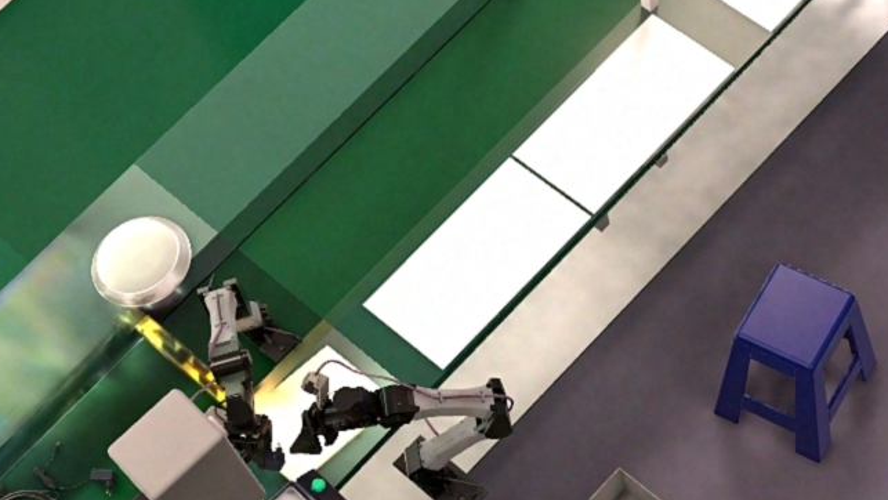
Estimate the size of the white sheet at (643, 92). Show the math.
True span ≈ 53.7 cm
Edge pixels: (552, 185), (694, 42)
Apparent span = √((694 − 552)² + (185 − 42)²) = 202 px
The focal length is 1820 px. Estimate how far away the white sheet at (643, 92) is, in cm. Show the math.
Distance = focal length × true span ÷ apparent span = 1820 × 53.7 ÷ 202 = 483.8 cm
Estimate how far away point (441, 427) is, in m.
5.167
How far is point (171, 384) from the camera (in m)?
4.503
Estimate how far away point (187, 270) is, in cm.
461.8
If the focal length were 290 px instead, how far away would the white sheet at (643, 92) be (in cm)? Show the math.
Distance = focal length × true span ÷ apparent span = 290 × 53.7 ÷ 202 = 77.1 cm
